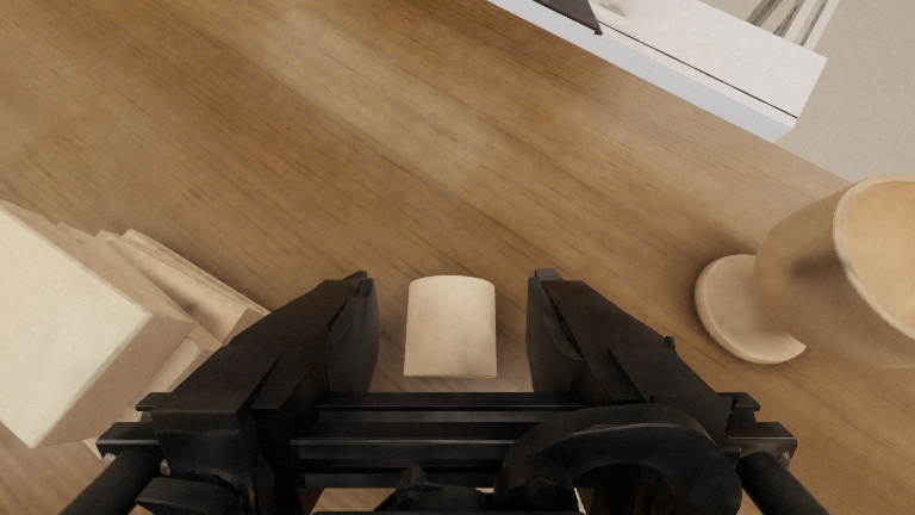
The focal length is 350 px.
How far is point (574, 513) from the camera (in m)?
0.035
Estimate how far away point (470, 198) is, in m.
0.152
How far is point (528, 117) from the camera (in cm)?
16.6
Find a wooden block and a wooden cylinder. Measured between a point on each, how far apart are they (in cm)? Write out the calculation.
Wooden block: pixel (190, 291), depth ≈ 10.7 cm
Wooden cylinder: pixel (468, 327), depth ≈ 10.5 cm
Gap in the image plane ≈ 8.6 cm
Depth gap = 10.7 − 10.5 = 0.2 cm
Total distance = √(gap in the image plane² + depth gap²) = √(8.6² + 0.2²) = 8.6 cm
